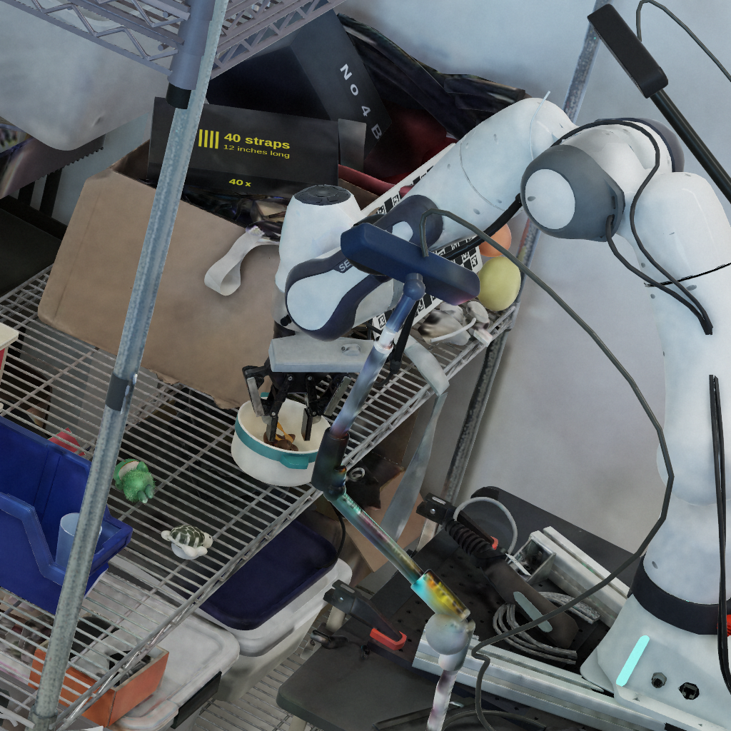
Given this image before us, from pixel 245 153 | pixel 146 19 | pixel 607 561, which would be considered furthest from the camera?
pixel 245 153

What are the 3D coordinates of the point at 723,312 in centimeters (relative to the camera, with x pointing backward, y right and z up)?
(-302.5, 39.0, 5.8)

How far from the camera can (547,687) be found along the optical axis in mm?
3186

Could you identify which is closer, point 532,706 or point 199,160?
point 532,706

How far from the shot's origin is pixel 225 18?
2.625 metres

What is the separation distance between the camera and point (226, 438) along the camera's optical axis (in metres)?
4.058

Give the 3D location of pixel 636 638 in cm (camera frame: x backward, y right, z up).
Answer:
(-317.4, 31.0, -31.2)

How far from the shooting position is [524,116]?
123.04 inches

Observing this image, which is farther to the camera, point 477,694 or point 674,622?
point 674,622

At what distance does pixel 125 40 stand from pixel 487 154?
0.949 meters

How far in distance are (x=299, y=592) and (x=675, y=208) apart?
4.032ft

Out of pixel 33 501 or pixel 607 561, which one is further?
pixel 607 561

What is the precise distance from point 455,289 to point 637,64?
1.724 feet

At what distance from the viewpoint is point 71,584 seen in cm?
294.3

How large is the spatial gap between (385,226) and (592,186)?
0.995 feet

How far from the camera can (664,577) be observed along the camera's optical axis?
10.317ft

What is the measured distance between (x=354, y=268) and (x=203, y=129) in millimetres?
609

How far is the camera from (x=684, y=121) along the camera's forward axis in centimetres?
333.3

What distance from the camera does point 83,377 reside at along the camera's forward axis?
15.303 ft

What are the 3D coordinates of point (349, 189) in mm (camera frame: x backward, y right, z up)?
(-3877, -22, 246)

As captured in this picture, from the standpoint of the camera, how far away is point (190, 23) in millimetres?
2613

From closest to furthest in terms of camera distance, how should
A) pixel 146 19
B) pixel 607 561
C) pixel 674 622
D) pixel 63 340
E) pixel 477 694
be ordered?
pixel 146 19, pixel 477 694, pixel 674 622, pixel 607 561, pixel 63 340

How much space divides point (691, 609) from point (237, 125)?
1.051m
